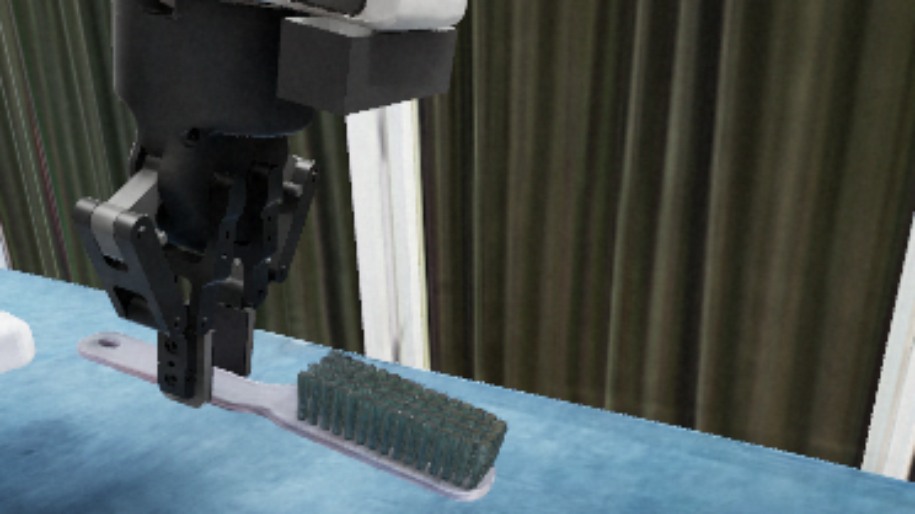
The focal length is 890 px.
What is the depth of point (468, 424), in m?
0.382
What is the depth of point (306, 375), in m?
0.378
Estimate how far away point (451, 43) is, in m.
0.361
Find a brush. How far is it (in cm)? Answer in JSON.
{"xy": [367, 431], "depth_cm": 38.2}
